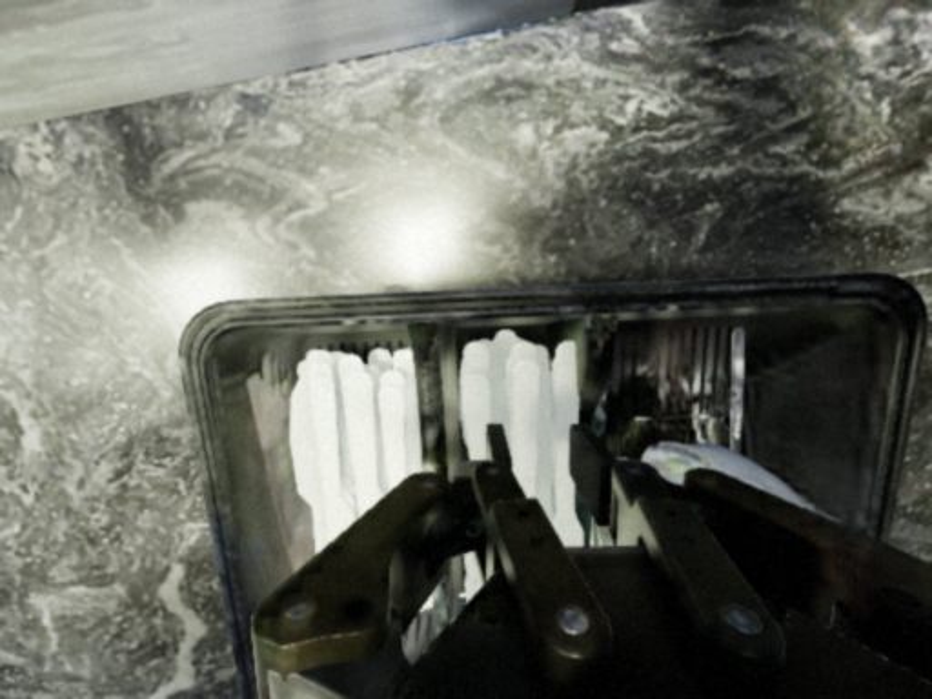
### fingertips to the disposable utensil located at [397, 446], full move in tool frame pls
Left by 6.4 centimetres, down by 2.1 centimetres, forward by 4.7 centimetres.

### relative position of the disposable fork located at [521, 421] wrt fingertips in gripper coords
Left by 0.1 centimetres, up by 0.0 centimetres, forward by 2.8 centimetres.

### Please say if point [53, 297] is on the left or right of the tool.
Left.

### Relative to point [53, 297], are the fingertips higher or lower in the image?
Lower.

